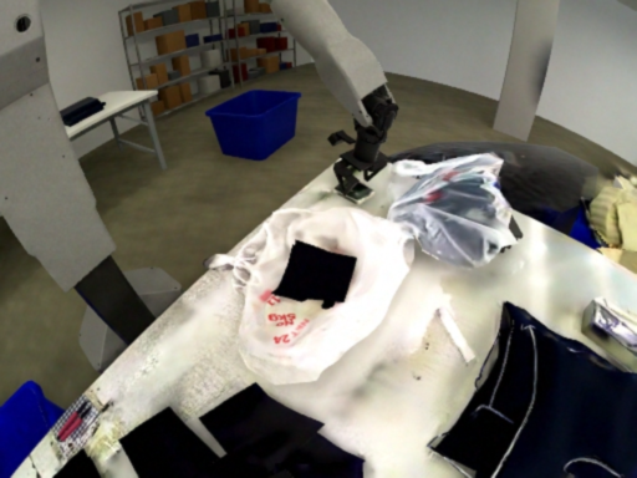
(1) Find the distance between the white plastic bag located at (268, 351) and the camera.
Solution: about 38 cm
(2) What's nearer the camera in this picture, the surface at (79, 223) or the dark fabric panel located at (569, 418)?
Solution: the dark fabric panel located at (569, 418)
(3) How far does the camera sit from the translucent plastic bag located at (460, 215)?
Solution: about 50 cm
